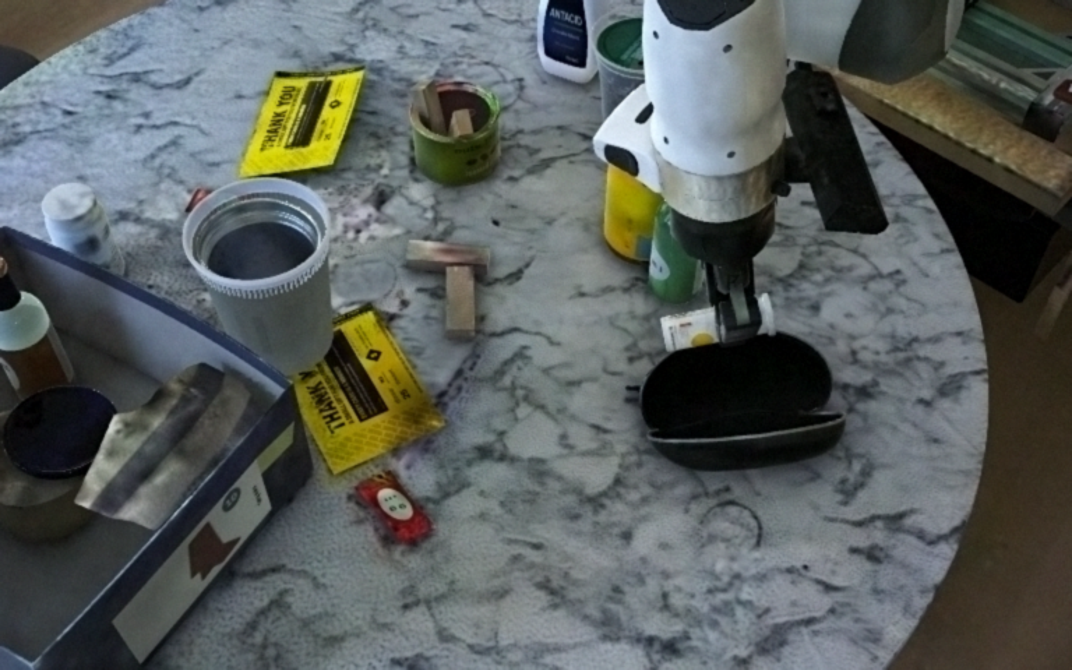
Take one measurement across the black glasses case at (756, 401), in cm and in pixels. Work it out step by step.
Real size ~ 15.9 cm
Edge pixels: (646, 424), (831, 387)
Size in pixels = sqrt((831 - 646)**2 + (424 - 387)**2) = 189 px
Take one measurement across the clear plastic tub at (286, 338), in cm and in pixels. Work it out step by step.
Real size ~ 10.1 cm
Edge pixels: (201, 278), (329, 275)
Size in pixels = sqrt((329 - 201)**2 + (278 - 275)**2) = 128 px
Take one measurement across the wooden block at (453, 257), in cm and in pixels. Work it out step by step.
Real size ~ 7.7 cm
Edge pixels: (406, 254), (489, 260)
Size in pixels = sqrt((489 - 406)**2 + (260 - 254)**2) = 83 px
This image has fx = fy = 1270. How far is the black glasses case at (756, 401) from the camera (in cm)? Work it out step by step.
Depth = focal length * real size / size in pixels = 1270 * 15.9 / 189 = 106.8 cm
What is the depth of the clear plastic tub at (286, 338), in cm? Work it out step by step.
Depth = focal length * real size / size in pixels = 1270 * 10.1 / 128 = 100.2 cm
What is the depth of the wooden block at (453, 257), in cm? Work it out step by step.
Depth = focal length * real size / size in pixels = 1270 * 7.7 / 83 = 117.8 cm
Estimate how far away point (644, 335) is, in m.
1.13
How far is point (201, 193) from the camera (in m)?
1.24
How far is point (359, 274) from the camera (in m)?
1.18
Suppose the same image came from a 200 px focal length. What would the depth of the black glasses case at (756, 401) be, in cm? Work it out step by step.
Depth = focal length * real size / size in pixels = 200 * 15.9 / 189 = 16.8 cm
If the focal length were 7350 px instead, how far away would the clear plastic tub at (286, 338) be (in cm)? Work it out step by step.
Depth = focal length * real size / size in pixels = 7350 * 10.1 / 128 = 580.0 cm
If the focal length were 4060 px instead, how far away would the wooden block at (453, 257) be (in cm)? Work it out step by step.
Depth = focal length * real size / size in pixels = 4060 * 7.7 / 83 = 376.7 cm
